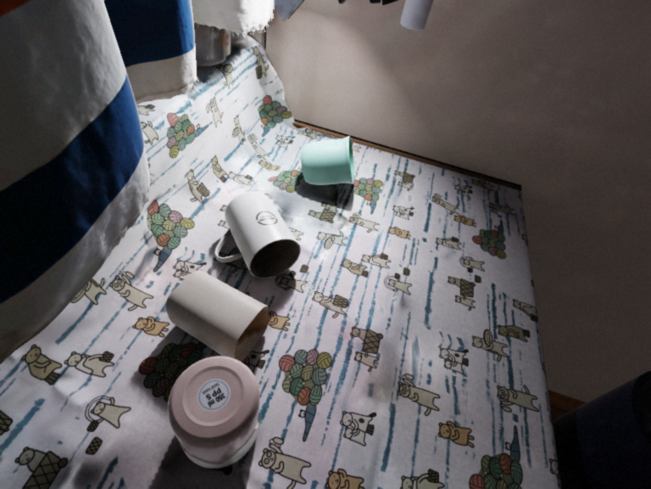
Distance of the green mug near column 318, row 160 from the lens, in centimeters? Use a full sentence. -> The z-distance from the camera to the green mug near column 318, row 160 is 64.7 cm.
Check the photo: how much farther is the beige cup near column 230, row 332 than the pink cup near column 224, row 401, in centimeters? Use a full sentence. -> The beige cup near column 230, row 332 is farther from the camera than the pink cup near column 224, row 401 by 7.4 cm.
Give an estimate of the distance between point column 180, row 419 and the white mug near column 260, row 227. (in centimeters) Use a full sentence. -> The actual distance between point column 180, row 419 and the white mug near column 260, row 227 is close to 25.9 cm.
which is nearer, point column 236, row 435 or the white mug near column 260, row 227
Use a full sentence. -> Of the two, point column 236, row 435 and the white mug near column 260, row 227, the one nearest the camera is point column 236, row 435.
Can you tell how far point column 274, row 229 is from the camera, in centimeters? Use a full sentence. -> The distance from the camera to point column 274, row 229 comes out to 50.8 cm.
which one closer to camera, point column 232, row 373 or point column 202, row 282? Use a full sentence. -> Comparing point column 232, row 373 with point column 202, row 282, the nearer to the camera is point column 232, row 373.
